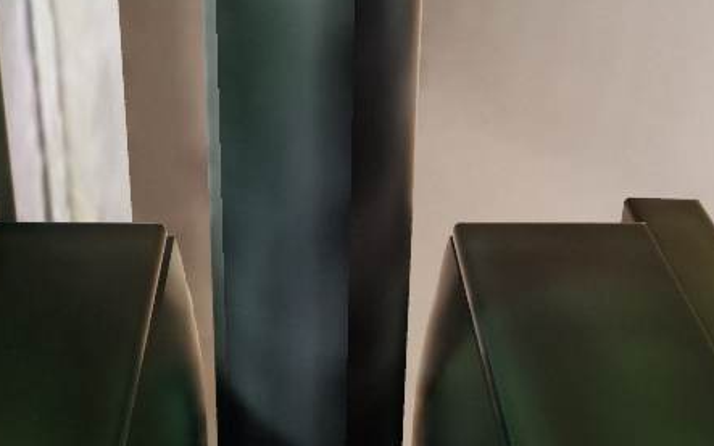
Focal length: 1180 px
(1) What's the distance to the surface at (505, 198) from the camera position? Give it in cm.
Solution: 22.5 cm
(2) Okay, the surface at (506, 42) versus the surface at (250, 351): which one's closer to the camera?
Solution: the surface at (250, 351)
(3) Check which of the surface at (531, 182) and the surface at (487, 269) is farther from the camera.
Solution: the surface at (531, 182)
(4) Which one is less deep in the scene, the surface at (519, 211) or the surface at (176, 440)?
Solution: the surface at (176, 440)
